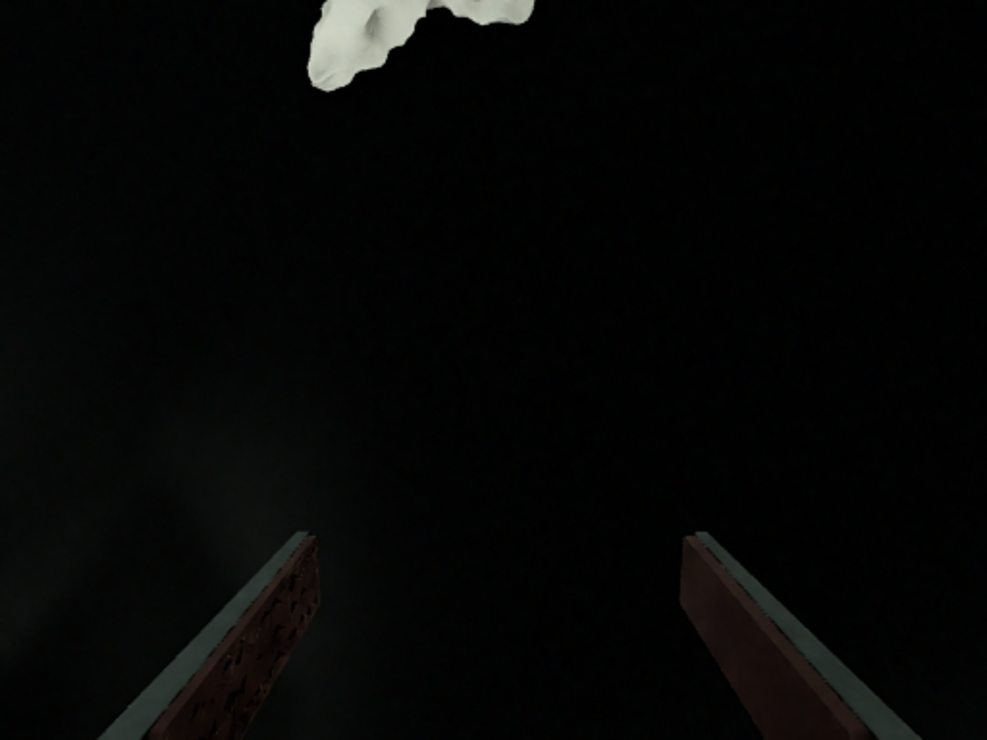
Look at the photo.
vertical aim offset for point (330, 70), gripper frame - up by 0.158m
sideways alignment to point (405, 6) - left by 0.035m
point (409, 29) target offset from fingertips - left by 0.034m, up by 0.172m, forward by 0.075m
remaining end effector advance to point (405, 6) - 0.072m
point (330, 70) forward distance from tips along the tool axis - 0.075m
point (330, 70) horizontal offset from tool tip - left by 0.064m
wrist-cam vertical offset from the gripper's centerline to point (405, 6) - up by 0.178m
